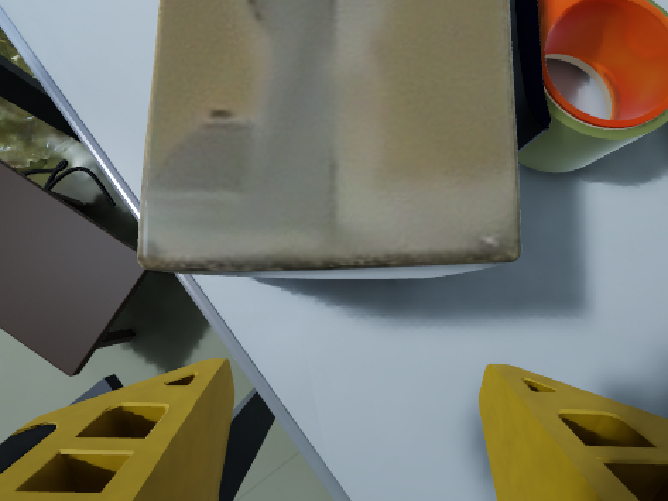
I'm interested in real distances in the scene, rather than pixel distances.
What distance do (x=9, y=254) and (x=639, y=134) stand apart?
968mm

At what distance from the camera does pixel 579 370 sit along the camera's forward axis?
24.5 cm

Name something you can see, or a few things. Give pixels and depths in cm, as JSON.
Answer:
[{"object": "low stool", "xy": [47, 247], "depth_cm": 75.4}]

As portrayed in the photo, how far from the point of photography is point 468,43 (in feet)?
0.445

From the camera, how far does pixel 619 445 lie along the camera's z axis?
0.218ft

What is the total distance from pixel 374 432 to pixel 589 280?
170 millimetres

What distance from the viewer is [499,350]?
0.248m

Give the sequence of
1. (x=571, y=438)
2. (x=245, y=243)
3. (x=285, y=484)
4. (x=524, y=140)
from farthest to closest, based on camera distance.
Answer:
(x=285, y=484), (x=524, y=140), (x=245, y=243), (x=571, y=438)

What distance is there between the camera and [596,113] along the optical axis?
26.3cm

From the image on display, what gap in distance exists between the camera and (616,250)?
0.253 metres

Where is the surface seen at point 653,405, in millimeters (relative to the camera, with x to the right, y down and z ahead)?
(200, 97, 242)

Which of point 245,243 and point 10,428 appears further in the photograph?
point 10,428

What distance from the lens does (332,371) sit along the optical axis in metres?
0.248

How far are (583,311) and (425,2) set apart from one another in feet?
0.700

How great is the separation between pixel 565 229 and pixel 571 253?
0.016 meters

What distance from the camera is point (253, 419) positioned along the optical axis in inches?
17.53

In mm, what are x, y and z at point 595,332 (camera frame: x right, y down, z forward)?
(168, 52, 248)
